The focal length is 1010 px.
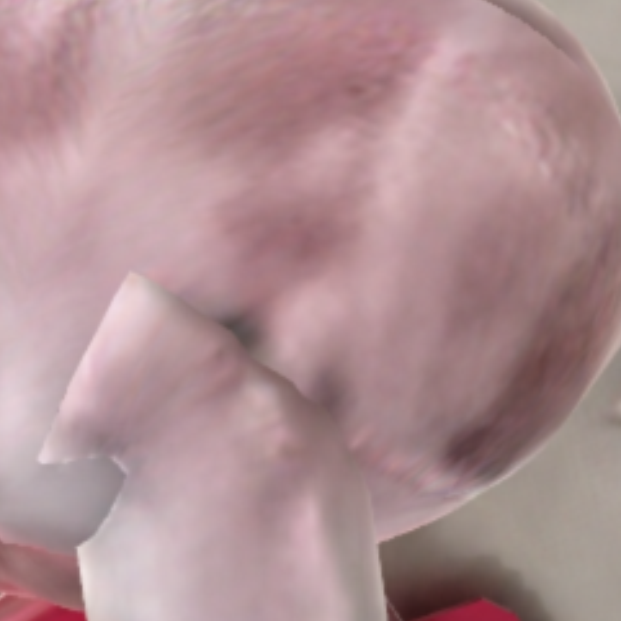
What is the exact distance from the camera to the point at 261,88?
0.255ft

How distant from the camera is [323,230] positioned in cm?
7.6

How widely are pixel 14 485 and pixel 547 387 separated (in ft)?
0.142

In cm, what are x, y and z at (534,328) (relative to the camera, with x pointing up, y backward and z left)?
(-0.1, -8.0, -1.8)

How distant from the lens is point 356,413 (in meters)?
0.078

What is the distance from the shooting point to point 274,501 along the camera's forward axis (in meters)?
0.073

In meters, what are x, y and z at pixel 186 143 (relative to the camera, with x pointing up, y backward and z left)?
(0.013, -0.077, 0.010)

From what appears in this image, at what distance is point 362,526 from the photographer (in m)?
0.078

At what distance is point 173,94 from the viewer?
0.078 metres

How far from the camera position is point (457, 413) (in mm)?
81

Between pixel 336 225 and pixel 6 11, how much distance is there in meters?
0.034

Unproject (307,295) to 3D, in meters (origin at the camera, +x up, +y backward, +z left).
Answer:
(0.001, -0.076, 0.000)

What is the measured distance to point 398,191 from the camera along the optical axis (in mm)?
76

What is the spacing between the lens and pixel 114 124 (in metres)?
0.078
